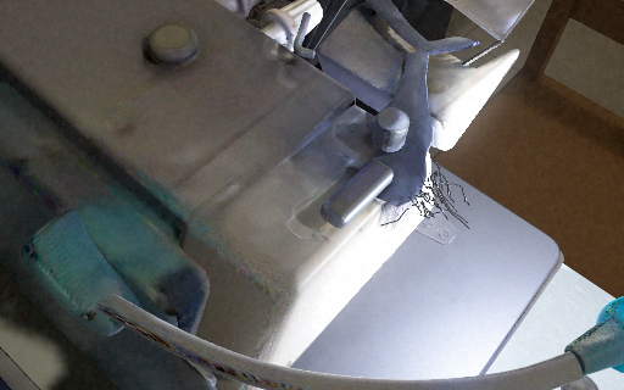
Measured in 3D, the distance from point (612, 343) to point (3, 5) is 0.275 m.
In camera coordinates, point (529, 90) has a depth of 1.031 m.
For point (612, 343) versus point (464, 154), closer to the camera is point (612, 343).
